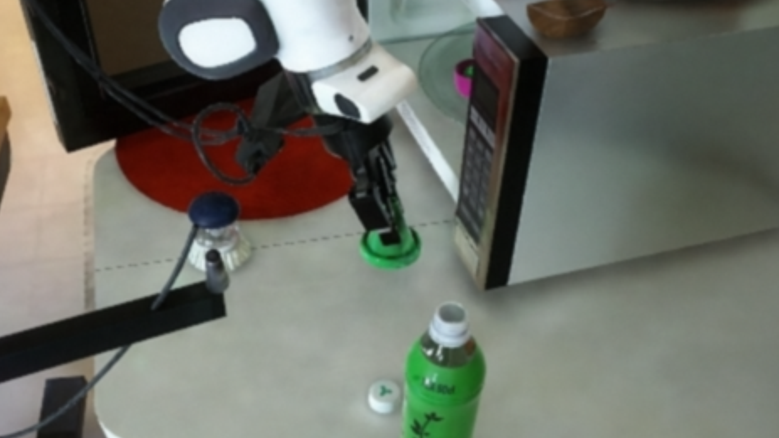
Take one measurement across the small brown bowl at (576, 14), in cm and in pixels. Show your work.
True size ≈ 7.1 cm
Edge pixels: (530, 22), (605, 12)
Size in pixels = √((605 − 530)² + (22 − 12)²) = 76 px
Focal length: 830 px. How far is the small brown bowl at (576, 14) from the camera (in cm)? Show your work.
Depth = focal length × true size / size in pixels = 830 × 7.1 / 76 = 77.5 cm
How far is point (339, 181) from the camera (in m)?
1.088
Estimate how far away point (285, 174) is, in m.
1.095
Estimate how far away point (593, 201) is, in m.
0.871
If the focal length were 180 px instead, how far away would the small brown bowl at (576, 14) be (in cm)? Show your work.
Depth = focal length × true size / size in pixels = 180 × 7.1 / 76 = 16.8 cm
